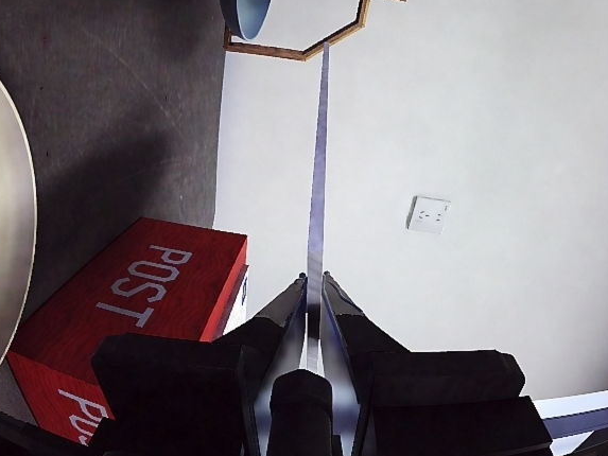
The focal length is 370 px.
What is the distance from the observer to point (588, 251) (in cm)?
83.8

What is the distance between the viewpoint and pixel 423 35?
63.1 cm

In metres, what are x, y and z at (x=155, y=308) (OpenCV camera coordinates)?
(-0.122, 0.067, 0.285)

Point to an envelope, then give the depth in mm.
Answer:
[312,290], 102 mm

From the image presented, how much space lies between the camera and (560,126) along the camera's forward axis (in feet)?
2.250

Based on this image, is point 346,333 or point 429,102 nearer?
point 346,333

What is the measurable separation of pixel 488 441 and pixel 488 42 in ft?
2.584

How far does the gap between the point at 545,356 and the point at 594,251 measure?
1.424 ft

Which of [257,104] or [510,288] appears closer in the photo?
[257,104]

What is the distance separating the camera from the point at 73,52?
23.6 centimetres

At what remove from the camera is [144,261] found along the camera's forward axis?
1.138ft

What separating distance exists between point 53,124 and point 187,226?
22.0cm

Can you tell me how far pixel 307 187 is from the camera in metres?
0.806

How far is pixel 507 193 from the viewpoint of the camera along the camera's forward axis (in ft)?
2.547

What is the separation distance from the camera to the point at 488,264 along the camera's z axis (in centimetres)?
87.3

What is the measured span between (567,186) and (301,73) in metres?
0.694

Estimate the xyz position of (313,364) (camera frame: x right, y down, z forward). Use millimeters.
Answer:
(3, 51, 133)

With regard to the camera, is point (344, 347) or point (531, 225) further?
point (531, 225)
